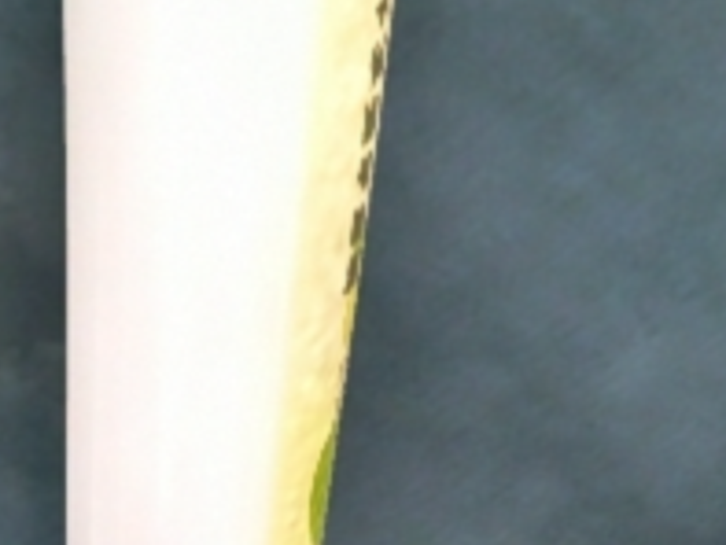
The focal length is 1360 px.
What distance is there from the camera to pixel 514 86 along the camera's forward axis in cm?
19.3

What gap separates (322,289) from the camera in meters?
0.169

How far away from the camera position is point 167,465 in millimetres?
177

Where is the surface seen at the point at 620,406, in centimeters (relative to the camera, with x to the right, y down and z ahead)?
(4.3, 2.3, 22.8)

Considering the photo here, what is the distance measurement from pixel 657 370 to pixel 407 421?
0.139 ft

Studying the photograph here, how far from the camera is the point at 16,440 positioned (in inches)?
8.68

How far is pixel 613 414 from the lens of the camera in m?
0.228

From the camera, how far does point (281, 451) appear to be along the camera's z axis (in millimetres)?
180

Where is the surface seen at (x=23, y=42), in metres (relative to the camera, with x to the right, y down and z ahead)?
(-0.045, -0.031, 0.183)

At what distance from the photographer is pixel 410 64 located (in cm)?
18.9

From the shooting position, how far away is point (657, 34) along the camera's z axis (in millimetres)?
190

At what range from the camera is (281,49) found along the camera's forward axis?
146 millimetres

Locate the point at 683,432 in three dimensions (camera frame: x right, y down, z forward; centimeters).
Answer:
(5.5, 2.7, 23.2)
